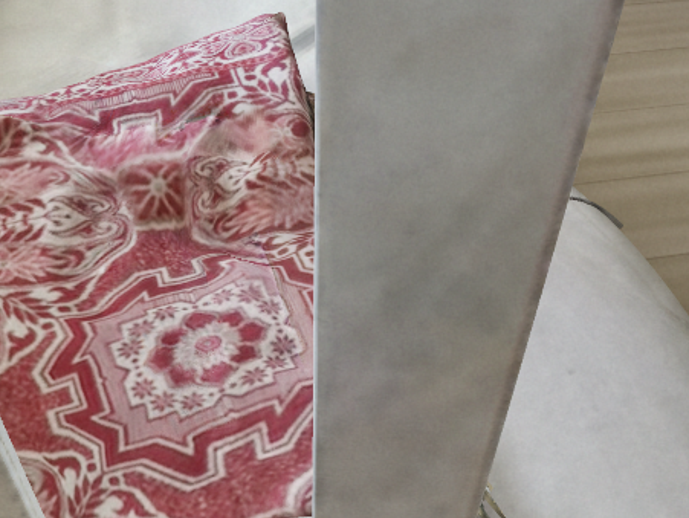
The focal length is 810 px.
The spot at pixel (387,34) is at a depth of 82 millimetres.
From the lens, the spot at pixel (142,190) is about 547 millimetres away.
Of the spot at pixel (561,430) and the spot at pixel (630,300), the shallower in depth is the spot at pixel (561,430).
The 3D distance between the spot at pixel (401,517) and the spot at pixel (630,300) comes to 495 millimetres.
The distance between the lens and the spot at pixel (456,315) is 108 millimetres.
